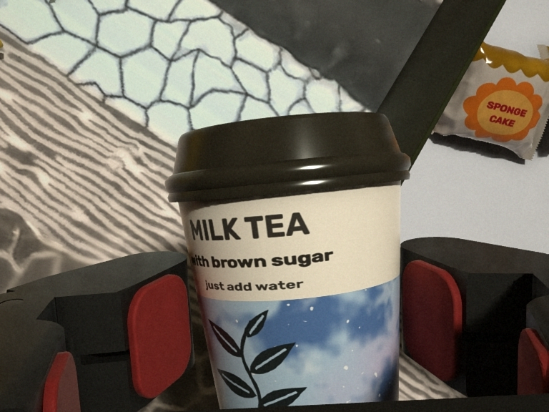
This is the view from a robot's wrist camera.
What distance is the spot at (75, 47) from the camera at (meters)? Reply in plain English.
The camera is 0.356 metres from the spot at (75, 47).

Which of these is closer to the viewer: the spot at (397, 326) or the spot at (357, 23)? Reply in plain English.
The nearer one is the spot at (397, 326).

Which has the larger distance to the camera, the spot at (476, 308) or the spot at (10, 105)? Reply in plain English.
The spot at (10, 105).

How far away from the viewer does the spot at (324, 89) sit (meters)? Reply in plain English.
That's 0.390 metres.

